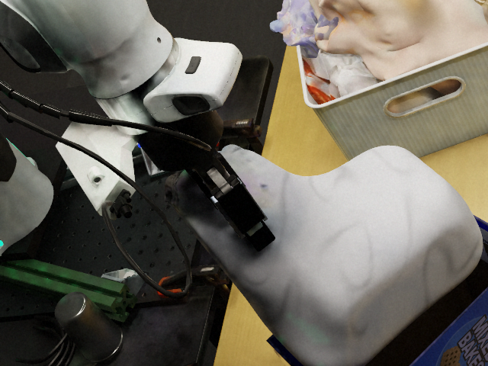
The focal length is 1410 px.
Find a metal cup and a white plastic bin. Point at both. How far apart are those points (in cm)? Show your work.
Metal cup: pixel (95, 331), depth: about 188.0 cm
White plastic bin: pixel (420, 130), depth: about 186.4 cm
Difference across the image: about 50.9 cm
Depth difference = 188.0 - 186.4 = 1.6 cm
Distance = sqrt(difference across the image^2 + depth difference^2) = sqrt(50.9^2 + 1.6^2) = 50.9 cm
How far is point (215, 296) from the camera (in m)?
1.910
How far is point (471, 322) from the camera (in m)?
1.438
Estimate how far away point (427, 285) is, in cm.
138.9
